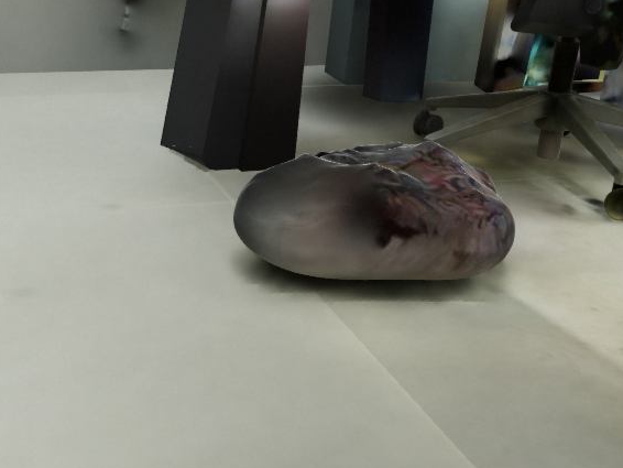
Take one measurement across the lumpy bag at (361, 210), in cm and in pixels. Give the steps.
True size ~ 39.6 cm
Edge pixels: (234, 210), (509, 210)
Apparent size = 509 - 234 = 275 px
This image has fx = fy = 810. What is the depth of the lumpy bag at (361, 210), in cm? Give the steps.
Distance = focal length * true size / apparent size = 810 * 39.6 / 275 = 116.6 cm
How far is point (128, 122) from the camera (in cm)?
207.5
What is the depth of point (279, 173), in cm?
120.1
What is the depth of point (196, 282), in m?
1.200
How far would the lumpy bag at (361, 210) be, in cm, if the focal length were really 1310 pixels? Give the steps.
Distance = focal length * true size / apparent size = 1310 * 39.6 / 275 = 188.6 cm
